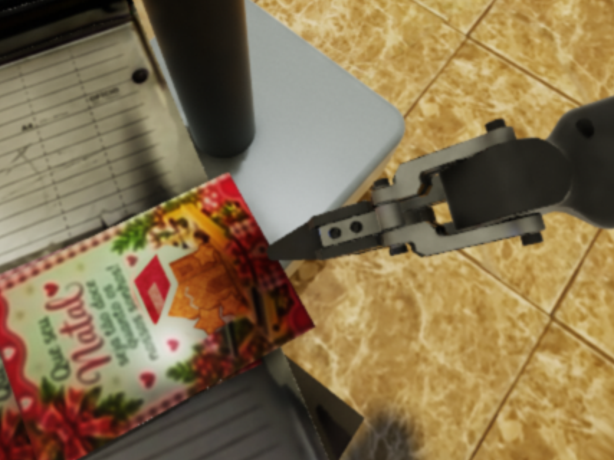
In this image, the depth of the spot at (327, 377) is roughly one hundred four centimetres.
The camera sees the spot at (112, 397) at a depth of twenty-two centimetres.
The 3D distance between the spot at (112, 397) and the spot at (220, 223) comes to ten centimetres.
